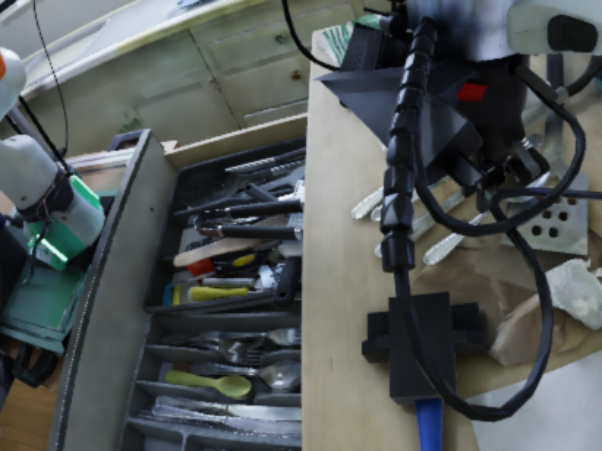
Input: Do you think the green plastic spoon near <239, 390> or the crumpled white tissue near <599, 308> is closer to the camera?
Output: The crumpled white tissue.
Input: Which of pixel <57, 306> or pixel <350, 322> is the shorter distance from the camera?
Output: Pixel <350, 322>.
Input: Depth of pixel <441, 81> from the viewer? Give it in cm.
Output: Around 20.5 centimeters.
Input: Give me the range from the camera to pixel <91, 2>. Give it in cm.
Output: Around 157.2 centimeters.
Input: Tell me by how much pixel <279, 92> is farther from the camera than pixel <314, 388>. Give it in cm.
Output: Around 99.8 centimeters.
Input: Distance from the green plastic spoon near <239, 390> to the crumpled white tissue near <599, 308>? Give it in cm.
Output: Around 47.0 centimeters.
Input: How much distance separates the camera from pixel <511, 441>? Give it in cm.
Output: Around 27.6 centimeters.
